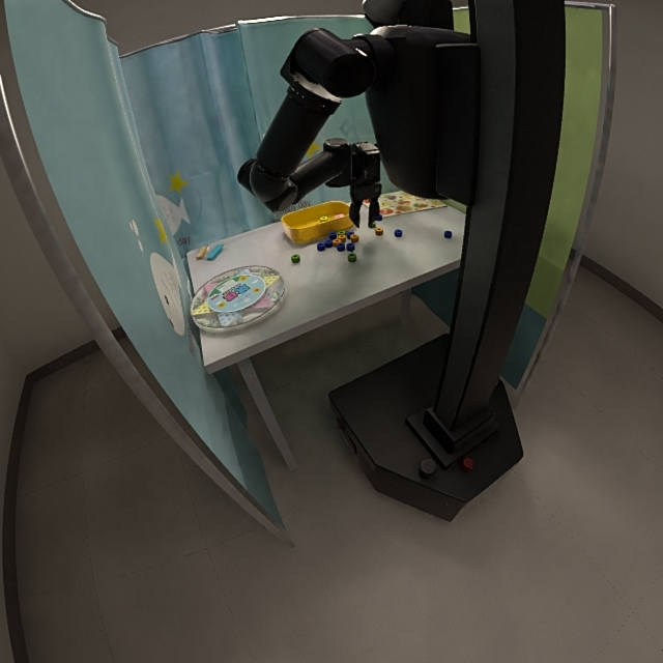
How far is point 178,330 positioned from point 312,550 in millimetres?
906

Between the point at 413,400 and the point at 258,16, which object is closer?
the point at 413,400

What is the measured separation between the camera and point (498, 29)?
27.9 centimetres

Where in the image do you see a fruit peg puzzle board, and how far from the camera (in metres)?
(394,204), 1.257 metres

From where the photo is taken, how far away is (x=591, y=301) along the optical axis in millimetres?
1786

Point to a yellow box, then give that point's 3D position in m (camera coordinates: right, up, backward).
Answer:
(305, 224), at (-0.099, 0.402, -1.205)

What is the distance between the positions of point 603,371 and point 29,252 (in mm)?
3372

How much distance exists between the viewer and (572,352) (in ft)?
4.963

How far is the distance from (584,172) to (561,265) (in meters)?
0.305

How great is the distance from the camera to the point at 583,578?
2.392 ft

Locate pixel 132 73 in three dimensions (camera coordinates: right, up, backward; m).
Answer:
(-0.650, 0.842, -0.715)

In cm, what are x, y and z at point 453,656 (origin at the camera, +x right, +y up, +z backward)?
(39.5, -105.3, -66.0)

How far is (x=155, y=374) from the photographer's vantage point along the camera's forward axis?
1.359 feet

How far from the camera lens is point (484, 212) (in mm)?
493

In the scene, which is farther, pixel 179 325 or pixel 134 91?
pixel 134 91

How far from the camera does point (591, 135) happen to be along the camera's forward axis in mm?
565

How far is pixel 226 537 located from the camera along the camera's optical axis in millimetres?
1070

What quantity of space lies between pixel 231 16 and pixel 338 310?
1.817 metres

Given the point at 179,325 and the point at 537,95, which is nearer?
the point at 537,95
